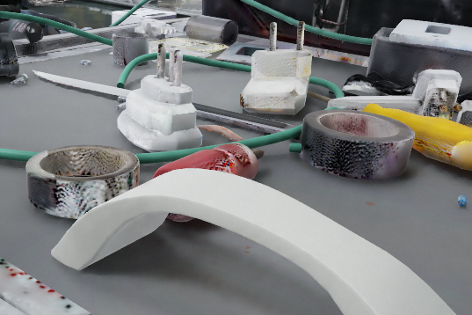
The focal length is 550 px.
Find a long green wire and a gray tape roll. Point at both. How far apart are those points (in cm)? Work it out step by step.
Long green wire: at (274, 14), depth ~ 53.4 cm
Gray tape roll: at (384, 158), depth ~ 27.5 cm
Difference across the image ~ 16.5 cm
Depth difference = 53.4 - 27.5 = 25.9 cm
Distance = sqrt(difference across the image**2 + depth difference**2) = sqrt(16.5**2 + 25.9**2) = 30.7 cm
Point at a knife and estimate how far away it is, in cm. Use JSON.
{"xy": [212, 113], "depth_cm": 35.2}
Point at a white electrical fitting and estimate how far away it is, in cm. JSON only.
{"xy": [143, 117], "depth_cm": 29.8}
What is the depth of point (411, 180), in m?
0.284
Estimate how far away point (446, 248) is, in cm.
22.4
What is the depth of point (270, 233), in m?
0.151
